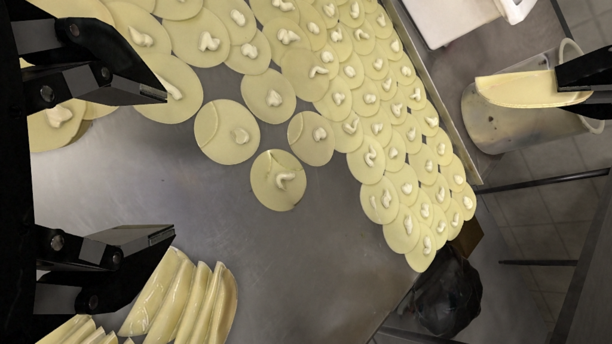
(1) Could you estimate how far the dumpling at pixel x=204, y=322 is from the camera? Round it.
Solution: The dumpling at pixel x=204, y=322 sits about 0.35 m away.
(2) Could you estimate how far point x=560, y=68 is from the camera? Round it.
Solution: Point x=560, y=68 sits about 0.26 m away.
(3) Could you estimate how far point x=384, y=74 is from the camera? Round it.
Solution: Point x=384, y=74 sits about 0.64 m away.
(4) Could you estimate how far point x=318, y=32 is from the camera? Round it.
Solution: Point x=318, y=32 sits about 0.56 m away.
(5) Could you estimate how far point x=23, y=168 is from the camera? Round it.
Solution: Point x=23, y=168 sits about 0.07 m away.
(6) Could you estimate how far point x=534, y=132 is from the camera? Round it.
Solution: Point x=534, y=132 sits about 0.67 m away.
